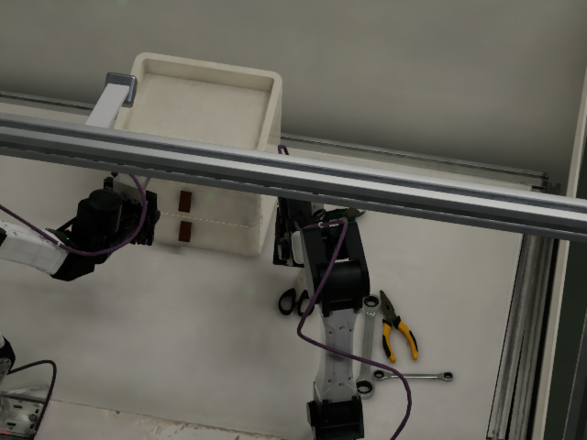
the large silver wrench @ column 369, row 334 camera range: 415 centimeters
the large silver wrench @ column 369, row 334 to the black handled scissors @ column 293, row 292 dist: 16 centimeters
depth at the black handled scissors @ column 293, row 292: 422 centimeters
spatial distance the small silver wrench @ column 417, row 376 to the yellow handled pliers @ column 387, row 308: 16 centimeters
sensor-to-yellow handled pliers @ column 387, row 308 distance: 420 centimeters
